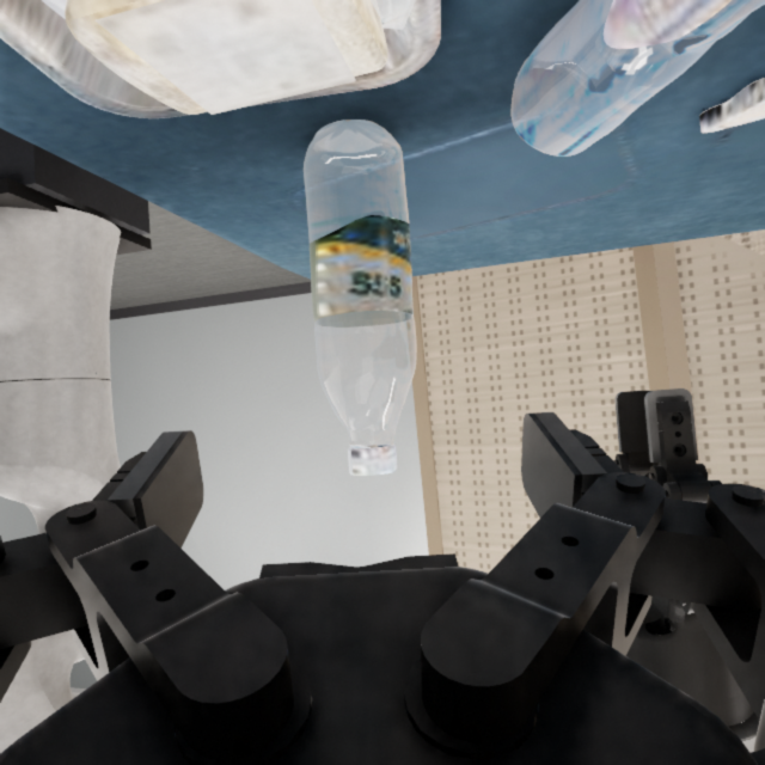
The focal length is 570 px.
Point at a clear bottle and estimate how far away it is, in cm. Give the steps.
Position in the image: (377, 312)
Opposite edges: (351, 119), (372, 447)
Apparent span = sqrt((372 - 351)^2 + (447 - 119)^2) = 329 px
Actual span: about 20.4 cm
Depth = focal length * actual span / apparent span = 570 * 20.4 / 329 = 35.3 cm
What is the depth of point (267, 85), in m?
0.245
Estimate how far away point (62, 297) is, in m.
0.475
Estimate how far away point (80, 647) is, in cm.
10.4
